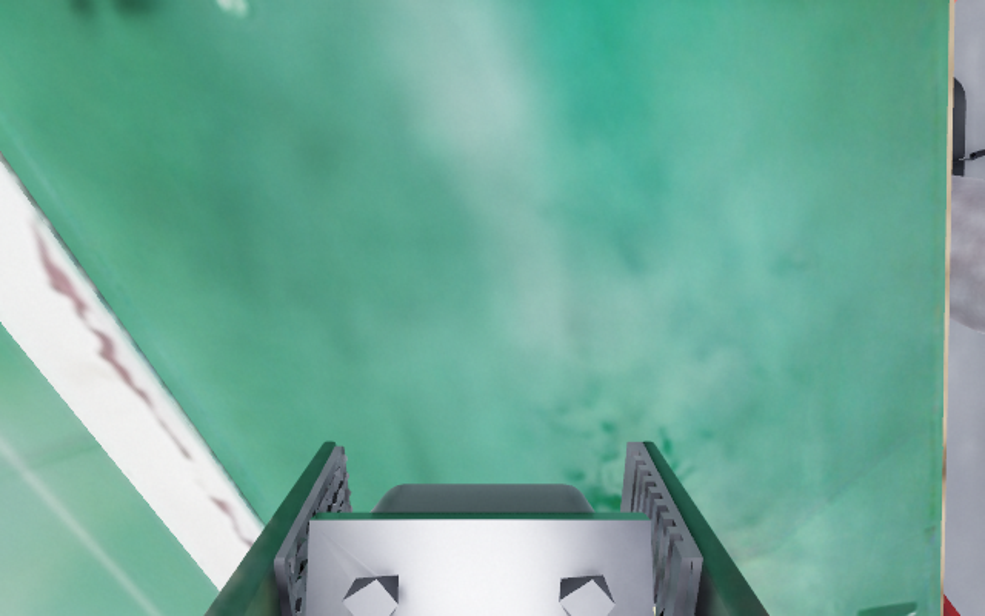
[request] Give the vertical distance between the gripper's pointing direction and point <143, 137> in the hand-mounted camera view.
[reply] 0.089 metres up
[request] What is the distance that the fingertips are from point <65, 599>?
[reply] about 0.268 metres
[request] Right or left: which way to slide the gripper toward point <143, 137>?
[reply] left
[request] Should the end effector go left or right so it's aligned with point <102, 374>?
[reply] left
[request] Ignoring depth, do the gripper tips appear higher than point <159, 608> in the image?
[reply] yes
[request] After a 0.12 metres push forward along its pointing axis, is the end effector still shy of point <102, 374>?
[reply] no
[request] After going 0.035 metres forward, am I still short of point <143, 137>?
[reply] yes
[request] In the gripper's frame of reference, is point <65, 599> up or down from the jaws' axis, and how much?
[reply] 0.134 metres down
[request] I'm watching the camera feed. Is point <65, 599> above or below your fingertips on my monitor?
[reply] below
